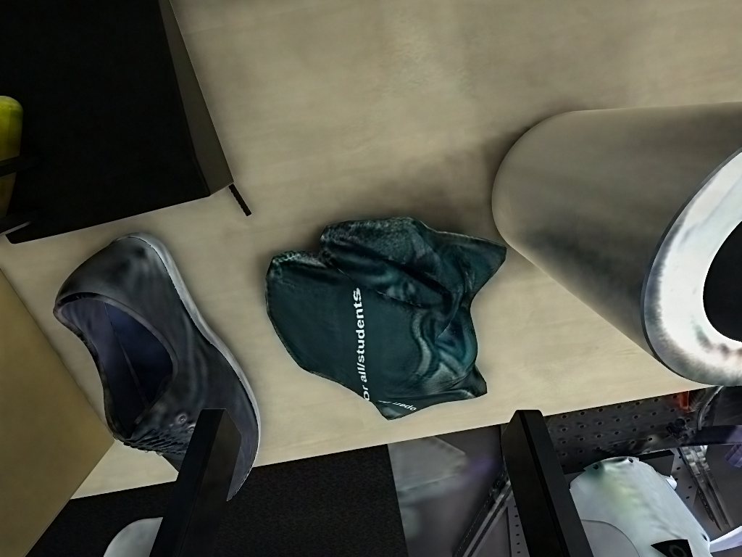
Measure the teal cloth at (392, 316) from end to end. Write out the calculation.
Physical span ≈ 16.1 cm
Edges: (266, 300), (474, 328)
Apparent span = √((474 − 266)² + (328 − 300)²) = 210 px
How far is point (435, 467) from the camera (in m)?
0.542
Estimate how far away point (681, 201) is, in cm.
11.3
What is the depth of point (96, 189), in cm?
20.0
